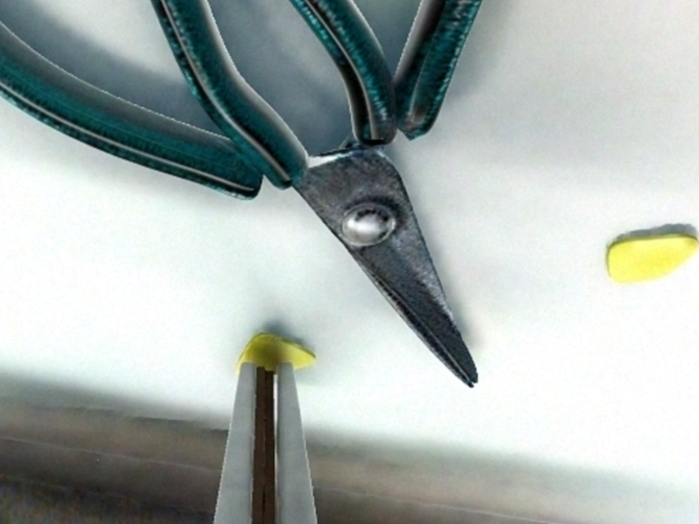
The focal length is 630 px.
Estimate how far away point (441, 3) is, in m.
0.10
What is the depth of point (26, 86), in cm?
11.1
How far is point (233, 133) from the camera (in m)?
0.12
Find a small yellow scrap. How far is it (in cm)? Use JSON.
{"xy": [675, 250], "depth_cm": 14.4}
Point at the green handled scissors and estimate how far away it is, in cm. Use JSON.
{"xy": [375, 233], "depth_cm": 13.0}
